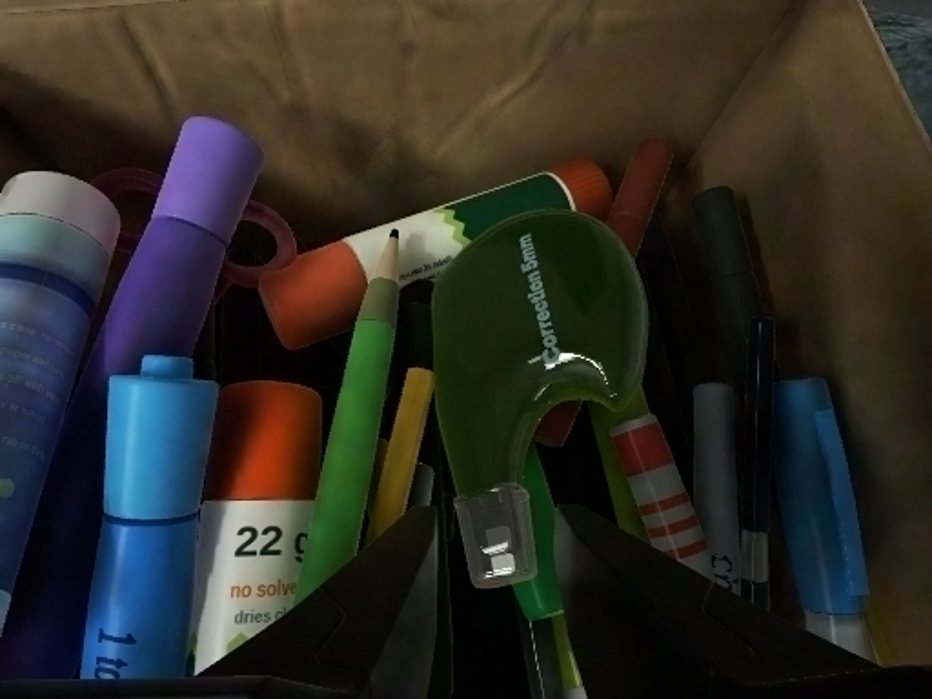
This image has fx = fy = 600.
> Robot, how far are your fingertips from the green pencil seen at (x=370, y=354), in meters? Leave out the unit.
0.046
> fingertips to the dark green tape dispenser seen at (x=550, y=310), full move in tool frame pls
(Unit: meters) Leave out the unit. Count right and down and forward as positive.
[0.014, -0.035, 0.031]
> Need the left-right offset of the spot at pixel (x=792, y=86) wrt the fingertips. (Unit: meters) Leave out the unit. Use signs: + is right.
0.078
> how should u move the fingers to reach the spot at pixel (x=916, y=472) (side, height, depth)
(Unit: meters) Leave out the unit. Count right and down and forward as positive.
[0.088, -0.003, 0.018]
